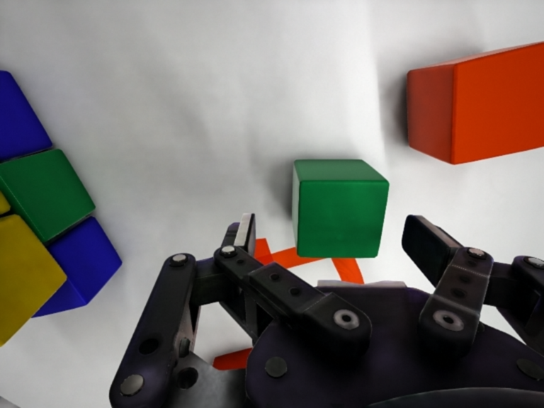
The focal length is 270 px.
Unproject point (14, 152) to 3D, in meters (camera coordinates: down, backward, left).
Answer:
(-0.030, -0.161, 0.152)

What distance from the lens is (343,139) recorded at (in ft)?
0.61

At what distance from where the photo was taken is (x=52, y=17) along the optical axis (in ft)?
0.53

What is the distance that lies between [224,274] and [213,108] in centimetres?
11.8

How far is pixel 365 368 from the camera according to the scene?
67 millimetres

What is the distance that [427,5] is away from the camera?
15.7cm

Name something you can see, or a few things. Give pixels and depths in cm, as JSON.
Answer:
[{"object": "green cube", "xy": [321, 199], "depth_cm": 15.1}, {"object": "red cube", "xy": [441, 100], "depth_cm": 13.9}]

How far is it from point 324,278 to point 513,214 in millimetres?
152

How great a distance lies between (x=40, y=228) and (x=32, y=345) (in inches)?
7.62

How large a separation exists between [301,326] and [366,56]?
0.533ft

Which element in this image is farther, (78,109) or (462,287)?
(78,109)

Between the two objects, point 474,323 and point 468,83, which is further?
point 468,83

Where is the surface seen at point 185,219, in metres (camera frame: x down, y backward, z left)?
(0.012, -0.213, 0.067)

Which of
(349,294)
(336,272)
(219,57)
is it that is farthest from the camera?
(336,272)

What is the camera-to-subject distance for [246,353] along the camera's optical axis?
0.859 feet

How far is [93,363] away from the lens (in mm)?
279

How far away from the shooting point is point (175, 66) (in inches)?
6.73

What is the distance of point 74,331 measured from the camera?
0.26 meters
